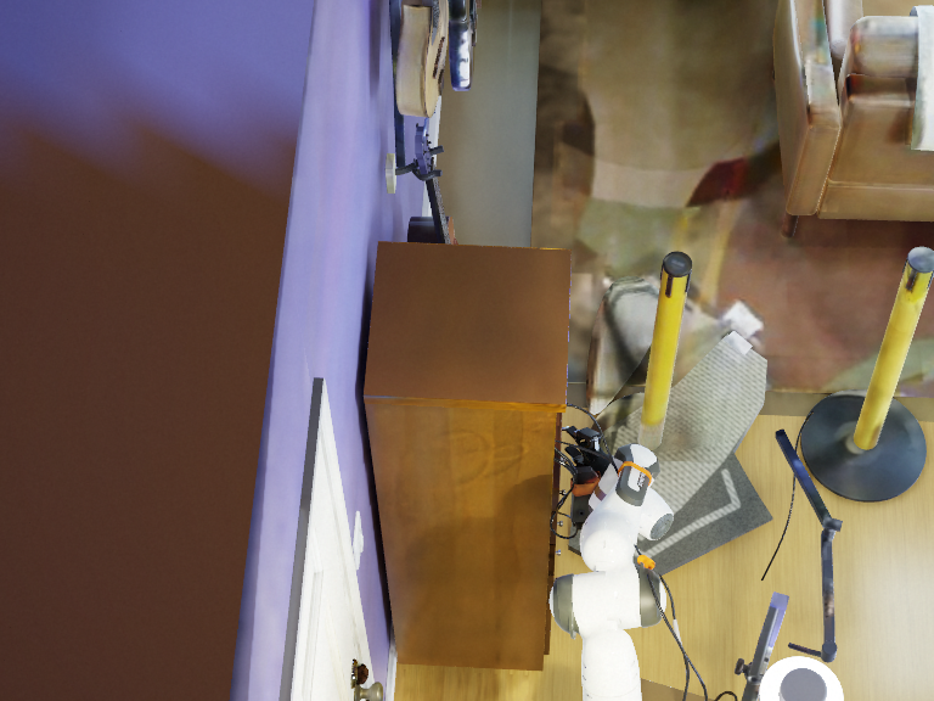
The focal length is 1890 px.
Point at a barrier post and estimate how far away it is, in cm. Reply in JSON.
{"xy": [675, 286], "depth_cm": 451.2}
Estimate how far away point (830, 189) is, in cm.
542.3
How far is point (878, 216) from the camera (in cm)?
553.1
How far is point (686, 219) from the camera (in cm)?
575.5
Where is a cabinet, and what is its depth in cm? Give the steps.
Pixel: (491, 391)
Edges: (371, 452), (553, 460)
Size in the image = √((553 − 371)² + (460 − 452)²) = 182 px
True size ≈ 38.4 cm
Depth = focal length × true size ÷ size in the image = 1890 × 38.4 ÷ 182 = 398.8 cm
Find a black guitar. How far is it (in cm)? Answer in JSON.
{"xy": [465, 26], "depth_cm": 408.5}
